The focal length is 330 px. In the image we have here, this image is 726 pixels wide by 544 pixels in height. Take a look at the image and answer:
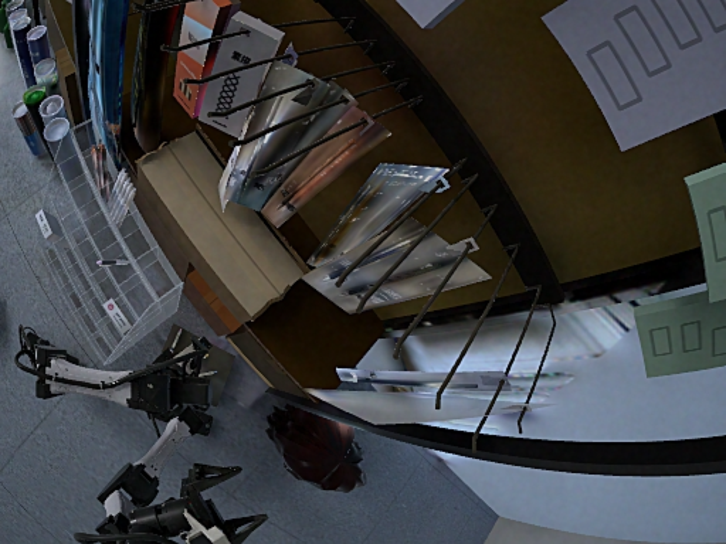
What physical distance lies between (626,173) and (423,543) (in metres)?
1.70

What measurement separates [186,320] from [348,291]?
655 millimetres

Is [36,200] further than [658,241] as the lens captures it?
Yes

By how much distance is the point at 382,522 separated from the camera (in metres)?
1.11

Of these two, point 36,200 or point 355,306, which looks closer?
point 355,306

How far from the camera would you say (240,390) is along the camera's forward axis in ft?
3.18

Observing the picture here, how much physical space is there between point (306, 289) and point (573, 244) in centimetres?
57.3

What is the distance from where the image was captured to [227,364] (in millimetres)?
932

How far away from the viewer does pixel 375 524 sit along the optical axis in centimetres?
109.2

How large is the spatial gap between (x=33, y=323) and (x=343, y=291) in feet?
3.20

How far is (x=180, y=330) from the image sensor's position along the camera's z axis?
867mm

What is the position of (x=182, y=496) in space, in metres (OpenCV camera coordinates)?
(-0.248, 0.309, 0.326)

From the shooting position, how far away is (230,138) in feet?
2.40

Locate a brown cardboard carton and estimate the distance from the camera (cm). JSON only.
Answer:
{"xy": [230, 244], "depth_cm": 57.2}

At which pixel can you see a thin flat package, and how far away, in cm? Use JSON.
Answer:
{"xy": [421, 376], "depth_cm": 44.0}

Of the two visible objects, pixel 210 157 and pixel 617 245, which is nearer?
pixel 617 245

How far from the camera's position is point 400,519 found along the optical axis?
3.813 ft

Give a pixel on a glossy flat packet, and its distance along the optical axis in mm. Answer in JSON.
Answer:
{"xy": [396, 190], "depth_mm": 374}

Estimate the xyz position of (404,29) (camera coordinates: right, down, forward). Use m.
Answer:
(0.059, -0.341, 0.368)

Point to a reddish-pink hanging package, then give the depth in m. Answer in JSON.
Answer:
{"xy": [309, 176], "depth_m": 0.398}

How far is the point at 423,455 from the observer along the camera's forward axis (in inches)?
51.54
